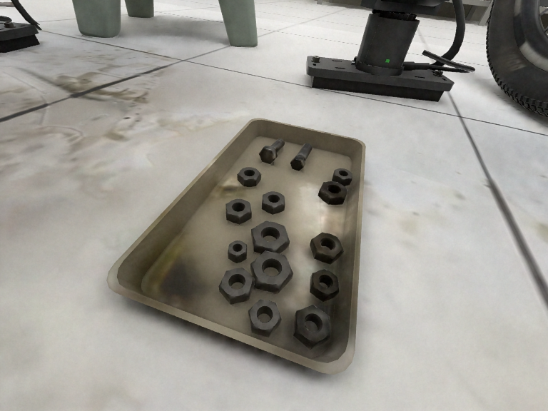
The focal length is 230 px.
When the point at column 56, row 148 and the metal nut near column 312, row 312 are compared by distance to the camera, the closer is the metal nut near column 312, row 312.
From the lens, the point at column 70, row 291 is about 10 centimeters away.
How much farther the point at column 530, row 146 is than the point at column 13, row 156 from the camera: 8 centimeters.
